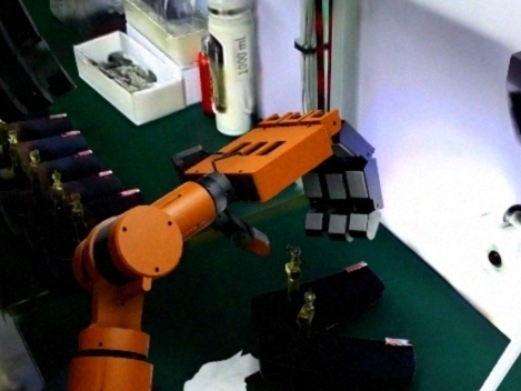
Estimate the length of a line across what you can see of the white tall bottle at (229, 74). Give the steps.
Physical size ≈ 8.8 cm
Opposite edges: (206, 76), (256, 73)
Apparent size = √((256 − 206)² + (76 − 73)²) = 50 px
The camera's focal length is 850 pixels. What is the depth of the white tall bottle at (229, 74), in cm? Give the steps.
Distance = focal length × physical size / apparent size = 850 × 8.8 / 50 = 149.6 cm
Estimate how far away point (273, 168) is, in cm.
88.8
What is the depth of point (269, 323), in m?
1.052
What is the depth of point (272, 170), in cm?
88.7
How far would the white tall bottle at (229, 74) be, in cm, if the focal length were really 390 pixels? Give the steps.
Distance = focal length × physical size / apparent size = 390 × 8.8 / 50 = 68.6 cm
